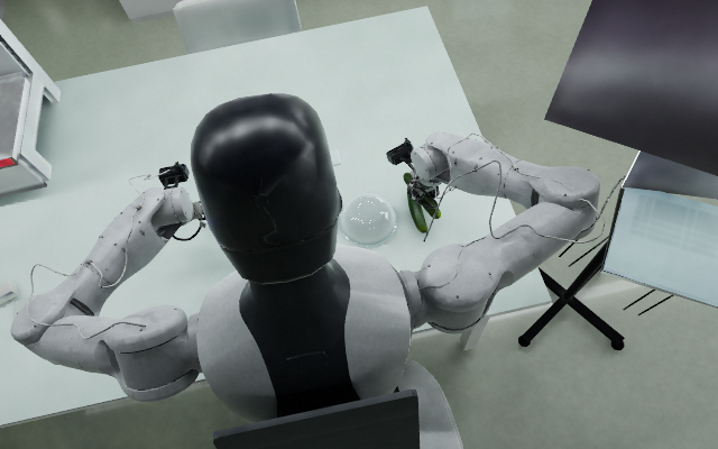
The estimated depth of the surface at [10, 272] from the camera is 5 feet.
The clear round glass bowl seen at [374, 214] sits 4 feet from the camera.
Comparing how far the surface at [633, 175] and the surface at [305, 62] are from the camera, the farther is the surface at [305, 62].
The camera depth at the surface at [186, 108] is 6 feet.
In the real scene, the clear round glass bowl seen at [374, 214] and the surface at [545, 156] are separated by 5 feet, point to point.
From the look of it, the surface at [545, 156] is 8 feet from the camera.
